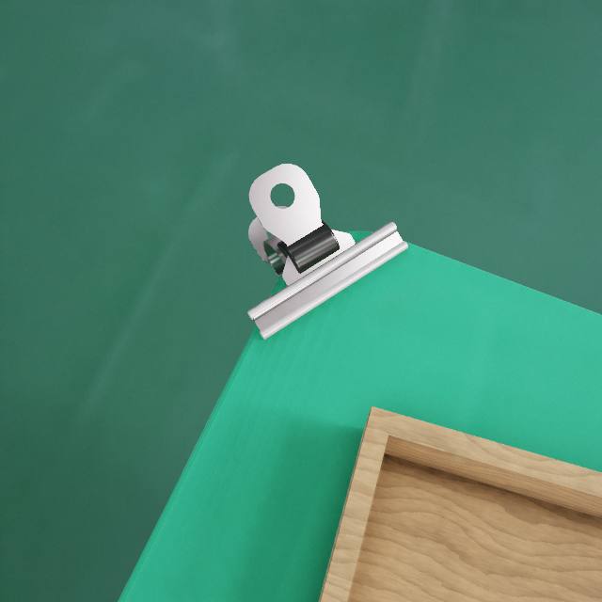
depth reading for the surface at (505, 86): 1185 mm
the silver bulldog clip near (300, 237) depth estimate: 268 mm
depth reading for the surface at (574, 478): 204 mm
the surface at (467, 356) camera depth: 262 mm
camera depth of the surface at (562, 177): 1103 mm
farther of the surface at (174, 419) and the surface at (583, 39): the surface at (583, 39)
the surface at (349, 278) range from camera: 273 mm
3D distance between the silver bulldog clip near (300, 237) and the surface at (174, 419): 744 mm
